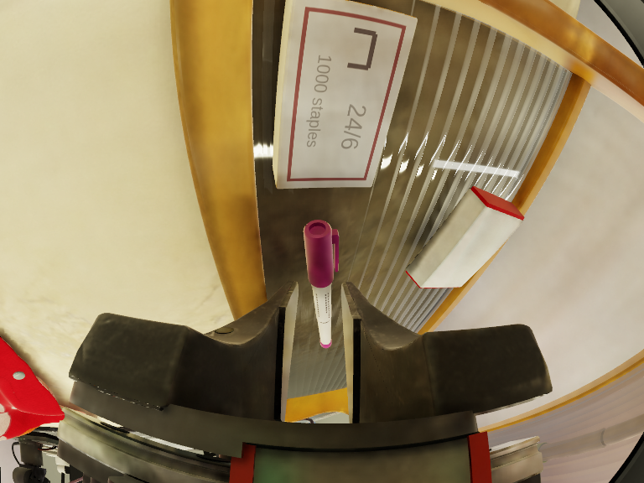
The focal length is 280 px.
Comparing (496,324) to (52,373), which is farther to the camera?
(496,324)

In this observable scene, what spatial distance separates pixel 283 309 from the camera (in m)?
0.103

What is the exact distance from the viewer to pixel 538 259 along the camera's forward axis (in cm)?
20.7

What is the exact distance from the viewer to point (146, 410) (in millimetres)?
26

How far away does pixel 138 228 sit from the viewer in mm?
97

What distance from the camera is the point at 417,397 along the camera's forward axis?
3.4cm

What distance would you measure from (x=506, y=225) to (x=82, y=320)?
258 mm

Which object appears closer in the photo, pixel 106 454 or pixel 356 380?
pixel 106 454

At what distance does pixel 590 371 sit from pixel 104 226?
359 millimetres

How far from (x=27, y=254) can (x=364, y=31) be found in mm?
159

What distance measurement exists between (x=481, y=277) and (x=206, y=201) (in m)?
0.311

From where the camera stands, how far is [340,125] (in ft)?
0.246

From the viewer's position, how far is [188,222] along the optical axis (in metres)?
0.106

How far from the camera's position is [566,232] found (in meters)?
0.174

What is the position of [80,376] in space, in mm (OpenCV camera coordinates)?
(-36, 20, 27)

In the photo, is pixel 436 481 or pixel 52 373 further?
pixel 52 373

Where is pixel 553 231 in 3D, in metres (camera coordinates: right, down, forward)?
(0.205, -0.009, 0.188)

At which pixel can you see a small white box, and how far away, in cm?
(327, 81), 6.4 cm
